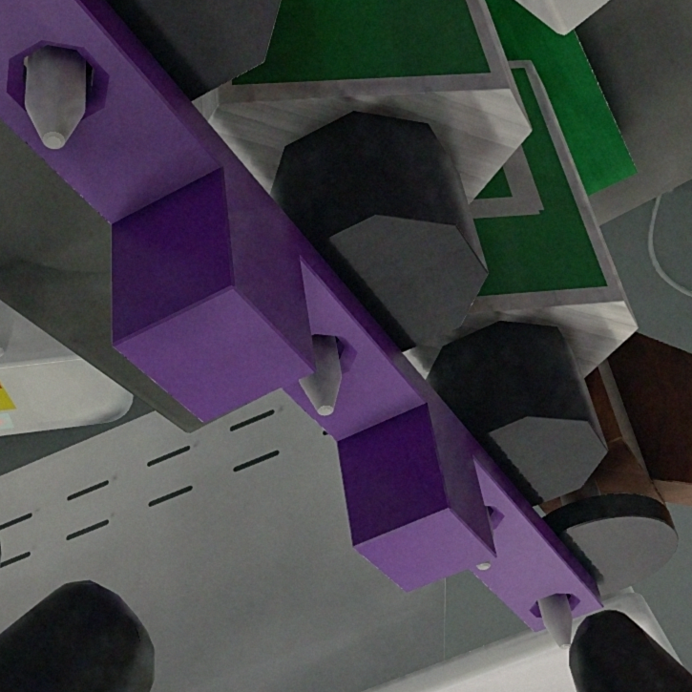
**Question:** From where this photo was taken, how far away is the purple bar @ [182, 292] in m? Return JSON.
**Answer:** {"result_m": 0.125}

**Question:** How far are the purple bar @ [182, 292] and point [281, 346] from each other in m? Return JSON.
**Answer:** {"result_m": 0.013}

**Question:** Which has the larger depth value, point [281, 346] or point [609, 333]? Return JSON.
**Answer:** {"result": "point [609, 333]"}

**Question:** What's the depth to point [522, 182] in m? Return JSON.
**Answer:** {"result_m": 0.227}

